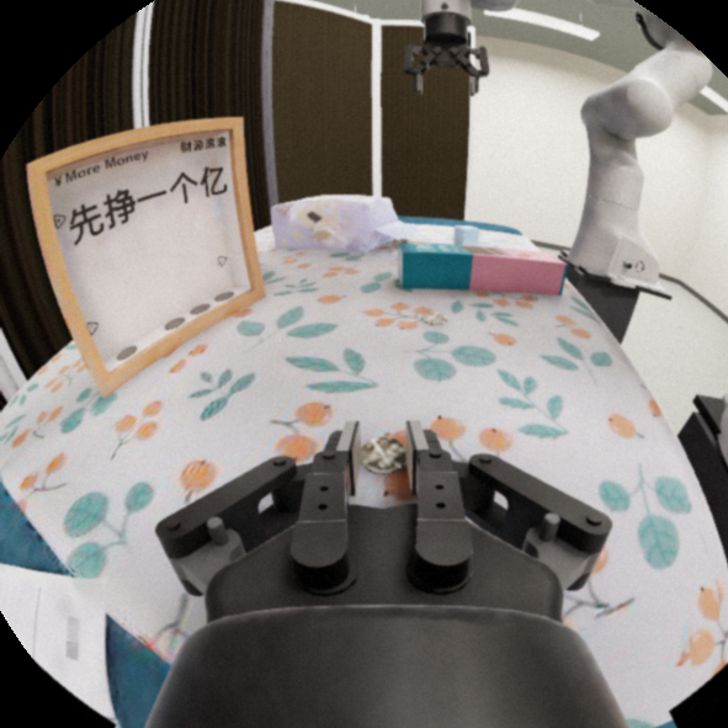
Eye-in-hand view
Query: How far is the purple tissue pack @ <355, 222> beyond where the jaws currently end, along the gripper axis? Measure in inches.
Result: 14.6 inches
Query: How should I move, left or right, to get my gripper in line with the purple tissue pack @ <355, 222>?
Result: Left
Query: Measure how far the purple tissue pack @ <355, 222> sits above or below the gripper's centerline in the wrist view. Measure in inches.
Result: 8.3 inches up
